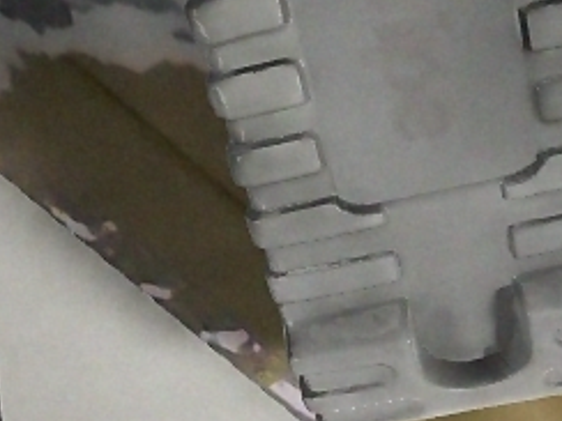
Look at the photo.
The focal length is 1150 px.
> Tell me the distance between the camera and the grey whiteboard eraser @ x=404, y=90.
6.0 inches
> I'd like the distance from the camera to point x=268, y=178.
6.1 inches
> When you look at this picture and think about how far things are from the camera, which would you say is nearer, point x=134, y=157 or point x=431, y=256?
point x=431, y=256
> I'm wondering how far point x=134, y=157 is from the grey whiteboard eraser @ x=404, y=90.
3.0 inches
